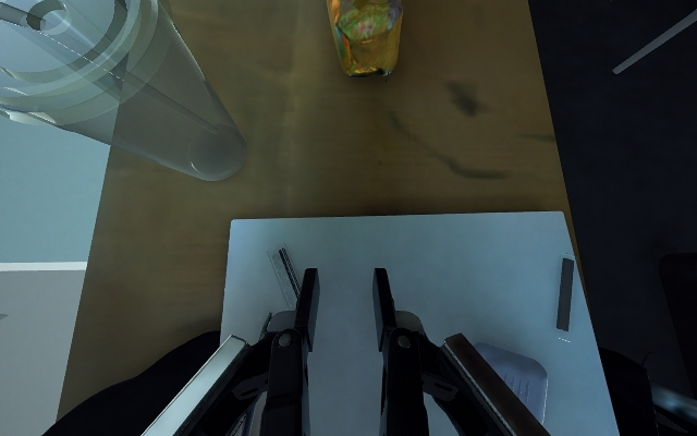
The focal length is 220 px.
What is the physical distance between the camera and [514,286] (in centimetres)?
18.0

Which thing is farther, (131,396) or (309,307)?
(131,396)

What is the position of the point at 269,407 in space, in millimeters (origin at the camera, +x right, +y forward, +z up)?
(-24, 65, -57)

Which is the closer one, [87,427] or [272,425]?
[272,425]

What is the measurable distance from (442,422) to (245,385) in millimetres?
159

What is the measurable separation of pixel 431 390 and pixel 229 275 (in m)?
0.166

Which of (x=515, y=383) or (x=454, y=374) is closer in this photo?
(x=454, y=374)

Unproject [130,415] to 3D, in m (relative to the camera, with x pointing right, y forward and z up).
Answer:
(-0.157, 0.155, -0.142)

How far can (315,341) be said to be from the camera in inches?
6.72

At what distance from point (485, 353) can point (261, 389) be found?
149mm

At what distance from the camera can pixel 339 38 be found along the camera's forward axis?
0.637 ft

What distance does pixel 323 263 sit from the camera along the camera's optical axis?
0.184m

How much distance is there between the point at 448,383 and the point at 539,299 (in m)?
0.156

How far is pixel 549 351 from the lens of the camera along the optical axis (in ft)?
0.556

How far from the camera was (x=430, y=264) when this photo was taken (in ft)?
0.603

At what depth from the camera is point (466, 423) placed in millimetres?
81

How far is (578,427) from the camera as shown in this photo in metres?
0.158
